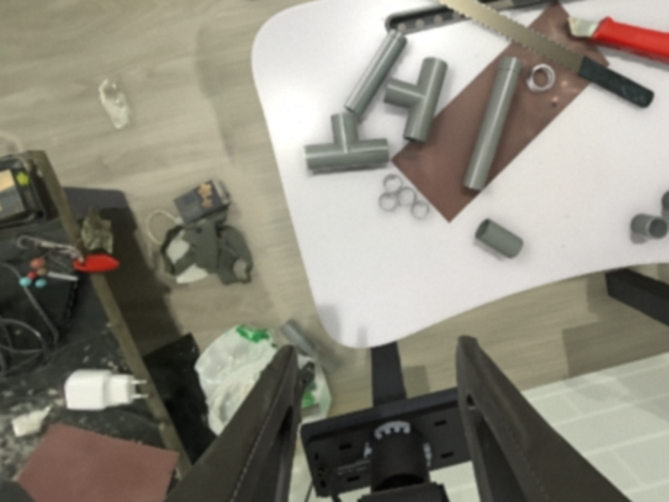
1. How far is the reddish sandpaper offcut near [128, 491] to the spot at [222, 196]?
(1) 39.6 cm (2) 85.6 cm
(1)
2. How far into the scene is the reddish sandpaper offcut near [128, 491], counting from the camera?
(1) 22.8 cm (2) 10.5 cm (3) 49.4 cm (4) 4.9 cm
(3)
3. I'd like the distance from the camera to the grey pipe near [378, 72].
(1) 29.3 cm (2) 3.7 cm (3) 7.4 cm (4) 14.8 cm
(1)
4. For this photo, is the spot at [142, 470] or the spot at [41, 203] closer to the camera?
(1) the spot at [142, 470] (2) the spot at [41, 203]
(2)
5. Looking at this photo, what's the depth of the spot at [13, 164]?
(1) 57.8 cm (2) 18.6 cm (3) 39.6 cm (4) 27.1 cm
(3)
